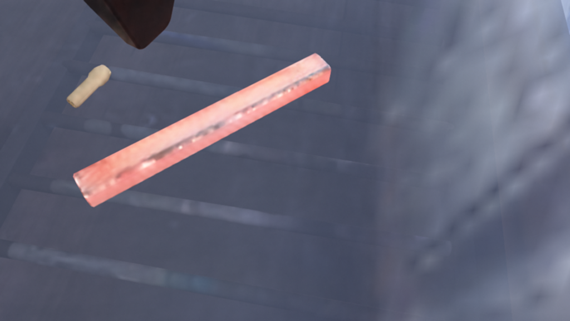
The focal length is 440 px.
width (the salmon-pink stick):
1 centimeter
length (the salmon-pink stick):
8 centimeters
d(the salmon-pink stick at pixel 193,137, the small beige tube at pixel 94,81):
4 centimeters
estimated depth of the small beige tube:
13 centimeters
